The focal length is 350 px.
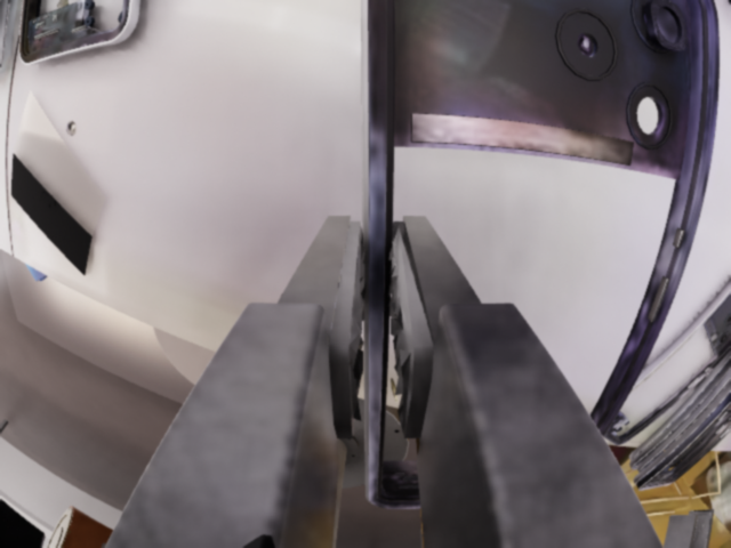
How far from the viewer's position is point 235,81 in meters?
0.12

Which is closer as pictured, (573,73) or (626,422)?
(573,73)

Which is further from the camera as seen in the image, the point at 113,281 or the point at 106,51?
the point at 113,281

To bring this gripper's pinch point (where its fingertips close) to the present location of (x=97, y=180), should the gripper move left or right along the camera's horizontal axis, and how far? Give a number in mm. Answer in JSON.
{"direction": "left", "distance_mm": 139}

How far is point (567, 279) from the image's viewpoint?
16.0 centimetres

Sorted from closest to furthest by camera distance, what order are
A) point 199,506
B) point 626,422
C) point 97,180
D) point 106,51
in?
1. point 199,506
2. point 106,51
3. point 97,180
4. point 626,422

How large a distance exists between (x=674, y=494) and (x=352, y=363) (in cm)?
85.5

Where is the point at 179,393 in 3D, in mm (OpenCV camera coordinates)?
(-804, 517, 1325)

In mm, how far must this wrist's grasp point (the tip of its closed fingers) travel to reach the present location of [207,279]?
125

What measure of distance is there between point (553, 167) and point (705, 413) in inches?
11.01

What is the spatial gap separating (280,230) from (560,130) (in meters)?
0.12

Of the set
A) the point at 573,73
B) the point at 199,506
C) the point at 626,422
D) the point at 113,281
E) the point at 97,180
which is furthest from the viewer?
the point at 626,422

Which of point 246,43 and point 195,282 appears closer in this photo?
point 246,43

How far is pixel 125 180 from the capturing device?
0.459 feet

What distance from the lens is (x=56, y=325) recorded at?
46.93 inches

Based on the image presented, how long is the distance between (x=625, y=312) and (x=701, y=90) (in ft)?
0.53

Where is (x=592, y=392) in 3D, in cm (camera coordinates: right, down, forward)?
(15.9, 8.3, 20.3)

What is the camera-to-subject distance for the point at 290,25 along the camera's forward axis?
11.0cm

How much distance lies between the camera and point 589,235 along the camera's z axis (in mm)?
148

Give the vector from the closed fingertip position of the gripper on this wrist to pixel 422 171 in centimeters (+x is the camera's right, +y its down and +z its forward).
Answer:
(2.1, -3.8, 6.7)

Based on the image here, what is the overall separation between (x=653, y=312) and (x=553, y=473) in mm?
85

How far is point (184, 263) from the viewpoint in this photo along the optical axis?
0.528 ft

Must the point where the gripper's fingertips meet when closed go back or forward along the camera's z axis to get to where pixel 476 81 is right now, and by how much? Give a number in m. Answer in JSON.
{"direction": "back", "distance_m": 0.017}

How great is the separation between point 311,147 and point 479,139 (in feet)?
0.30

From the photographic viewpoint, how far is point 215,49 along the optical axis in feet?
0.37

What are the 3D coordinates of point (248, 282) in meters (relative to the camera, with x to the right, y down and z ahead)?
(-0.057, 0.004, 0.165)

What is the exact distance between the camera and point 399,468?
10.0cm
